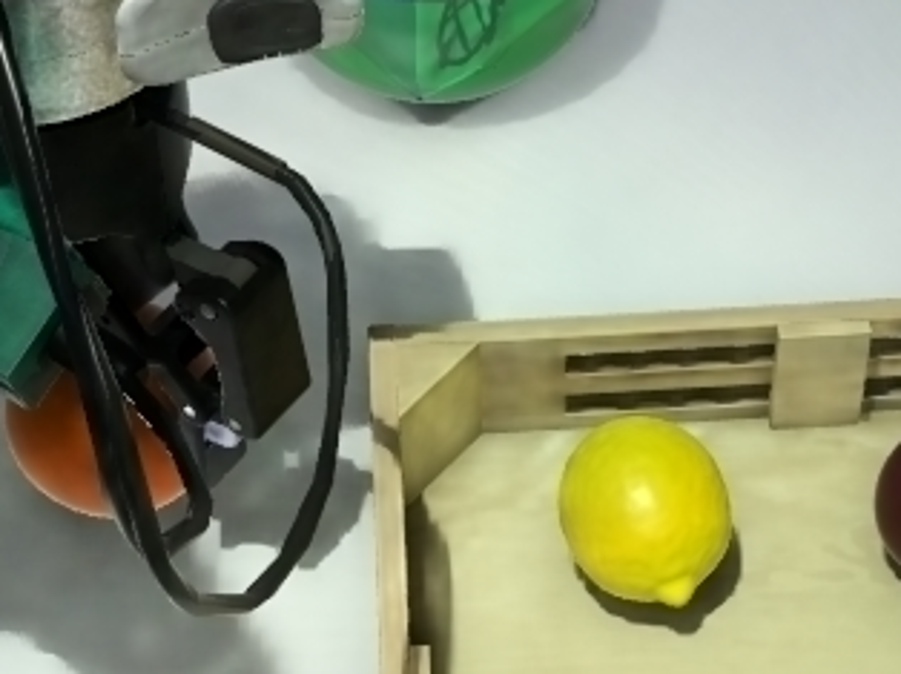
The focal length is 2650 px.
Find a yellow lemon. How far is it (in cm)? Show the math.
Location: (626, 537)
Edges: (579, 444), (708, 573)
Apparent size = sqrt((708 - 579)^2 + (573 - 444)^2) = 182 px
Real size: about 5.6 cm
Distance = focal length * real size / apparent size = 2650 * 5.6 / 182 = 81.5 cm
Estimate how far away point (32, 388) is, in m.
0.662
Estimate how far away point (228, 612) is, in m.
0.586
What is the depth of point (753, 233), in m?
0.959
